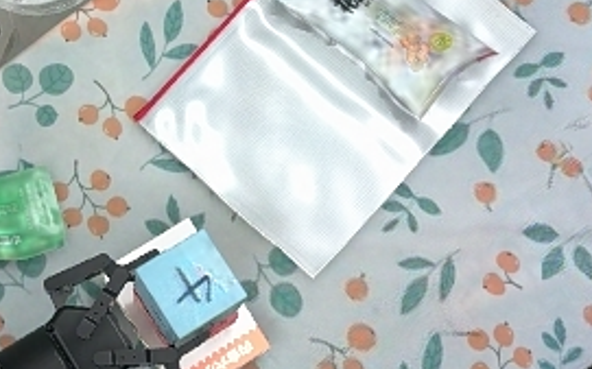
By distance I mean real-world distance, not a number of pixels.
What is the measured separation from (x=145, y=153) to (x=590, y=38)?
0.474 m

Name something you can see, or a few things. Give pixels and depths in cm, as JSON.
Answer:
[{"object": "blue cube block", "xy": [182, 278], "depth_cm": 101.0}]

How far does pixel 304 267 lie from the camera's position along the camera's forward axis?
121.7 centimetres

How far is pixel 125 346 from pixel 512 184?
459mm

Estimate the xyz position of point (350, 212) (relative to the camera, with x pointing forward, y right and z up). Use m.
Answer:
(1.234, 0.054, -0.028)

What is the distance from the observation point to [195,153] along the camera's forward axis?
48.24 inches

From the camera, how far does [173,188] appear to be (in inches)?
48.11

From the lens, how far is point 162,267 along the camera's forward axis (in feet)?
3.312

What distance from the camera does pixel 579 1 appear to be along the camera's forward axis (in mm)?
1311

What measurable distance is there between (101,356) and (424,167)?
1.379 feet

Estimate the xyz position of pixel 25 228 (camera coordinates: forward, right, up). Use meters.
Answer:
(1.189, -0.263, -0.042)

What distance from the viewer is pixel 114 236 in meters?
1.206

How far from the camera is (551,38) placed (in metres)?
1.299

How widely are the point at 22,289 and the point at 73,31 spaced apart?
26.5 cm

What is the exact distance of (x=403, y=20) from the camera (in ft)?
4.065
